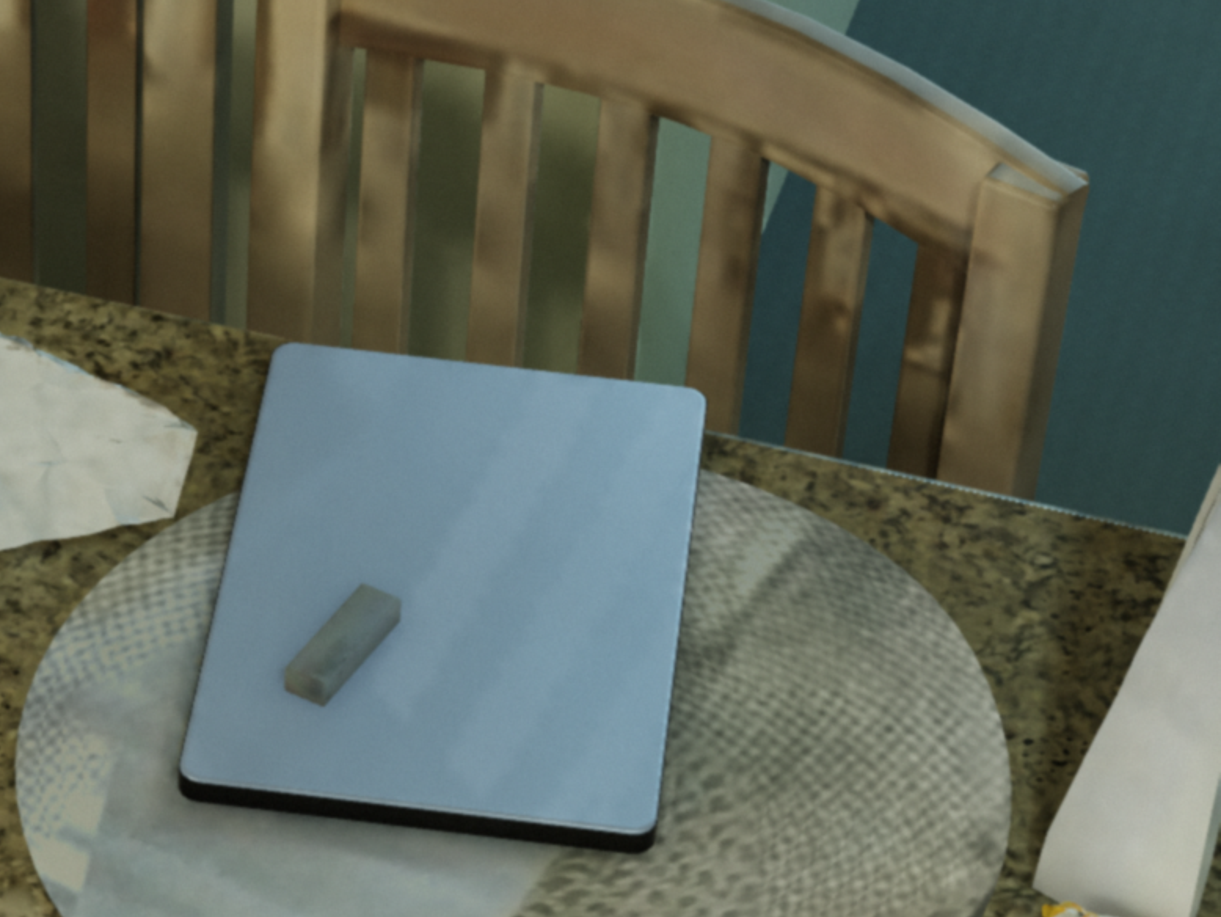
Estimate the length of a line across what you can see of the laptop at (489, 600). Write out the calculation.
Actual size ≈ 20.0 cm
Opposite edges: (223, 568), (680, 623)
Size in the image = √((680 − 223)² + (623 − 568)²) = 460 px
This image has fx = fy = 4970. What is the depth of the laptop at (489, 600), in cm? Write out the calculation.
Distance = focal length × actual size ÷ size in the image = 4970 × 20.0 ÷ 460 = 216.1 cm
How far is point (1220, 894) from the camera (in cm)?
206.2
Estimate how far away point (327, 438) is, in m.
2.23
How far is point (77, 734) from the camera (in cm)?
209.8
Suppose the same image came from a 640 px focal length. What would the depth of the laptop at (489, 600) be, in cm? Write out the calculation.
Distance = focal length × actual size ÷ size in the image = 640 × 20.0 ÷ 460 = 27.8 cm
